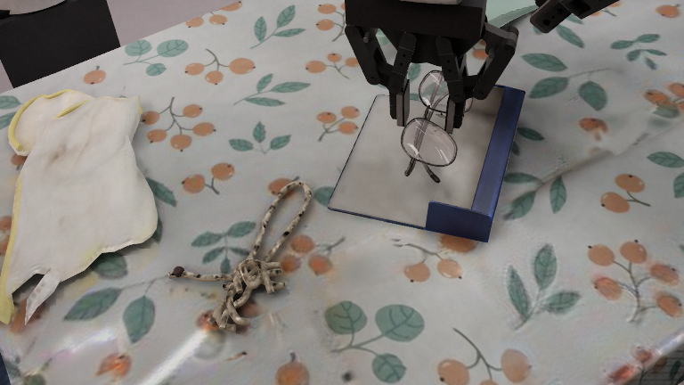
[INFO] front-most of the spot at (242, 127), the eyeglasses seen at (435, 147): The eyeglasses seen at (435, 147).
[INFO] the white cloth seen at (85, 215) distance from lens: 65.3 centimeters.
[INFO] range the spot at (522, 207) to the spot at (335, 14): 34.0 centimeters.
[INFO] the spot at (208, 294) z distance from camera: 61.1 centimeters.
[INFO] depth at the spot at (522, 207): 65.8 centimeters.
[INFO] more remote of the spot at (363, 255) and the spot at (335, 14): The spot at (335, 14).
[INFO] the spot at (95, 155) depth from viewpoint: 69.8 centimeters.
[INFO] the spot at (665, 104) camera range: 73.9 centimeters.
